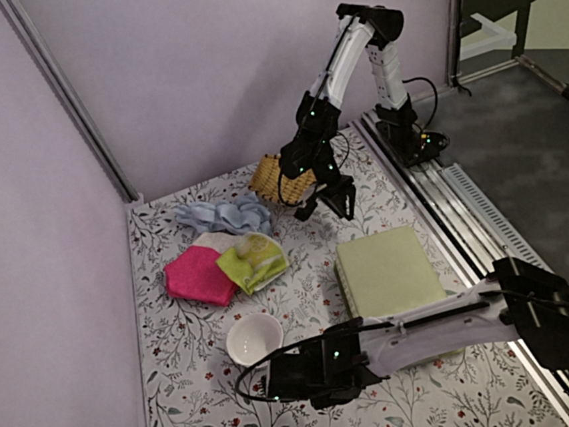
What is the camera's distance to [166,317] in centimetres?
112.8

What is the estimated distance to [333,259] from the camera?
3.737ft

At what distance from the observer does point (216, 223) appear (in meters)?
1.258

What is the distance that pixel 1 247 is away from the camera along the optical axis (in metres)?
0.713

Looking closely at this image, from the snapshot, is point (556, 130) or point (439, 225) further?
point (556, 130)

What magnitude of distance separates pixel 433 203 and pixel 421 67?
1.534 feet

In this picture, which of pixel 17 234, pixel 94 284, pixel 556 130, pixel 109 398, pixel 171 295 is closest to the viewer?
pixel 17 234

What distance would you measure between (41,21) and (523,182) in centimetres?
117.7

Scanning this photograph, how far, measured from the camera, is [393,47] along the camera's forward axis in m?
1.089

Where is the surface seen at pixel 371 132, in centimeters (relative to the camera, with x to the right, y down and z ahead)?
(25.8, -24.0, 144.6)

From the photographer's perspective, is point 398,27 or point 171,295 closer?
point 398,27

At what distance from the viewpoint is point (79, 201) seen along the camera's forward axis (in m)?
1.096

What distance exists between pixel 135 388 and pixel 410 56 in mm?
1124

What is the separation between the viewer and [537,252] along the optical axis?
1032 mm

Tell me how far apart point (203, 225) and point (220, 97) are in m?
0.358

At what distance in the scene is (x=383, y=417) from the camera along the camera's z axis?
875mm

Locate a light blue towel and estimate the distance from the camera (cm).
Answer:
(243,222), 120.3 cm

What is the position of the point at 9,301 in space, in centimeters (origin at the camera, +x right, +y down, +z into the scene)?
(-39.1, 12.5, 68.3)
